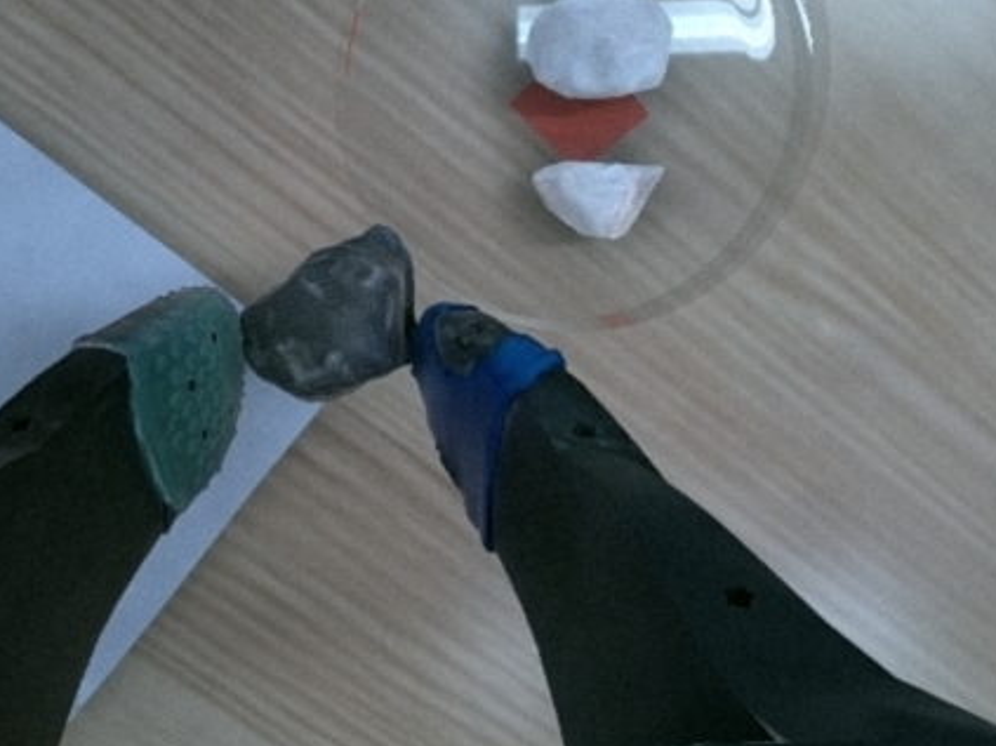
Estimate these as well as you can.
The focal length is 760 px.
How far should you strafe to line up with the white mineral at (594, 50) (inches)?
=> My estimate is 1.9in right.
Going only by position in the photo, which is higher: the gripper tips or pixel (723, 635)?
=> In the photo, the gripper tips appear higher than pixel (723, 635).
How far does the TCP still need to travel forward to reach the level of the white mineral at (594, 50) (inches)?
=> 1.6in along the approach axis.
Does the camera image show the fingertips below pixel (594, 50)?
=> Yes.
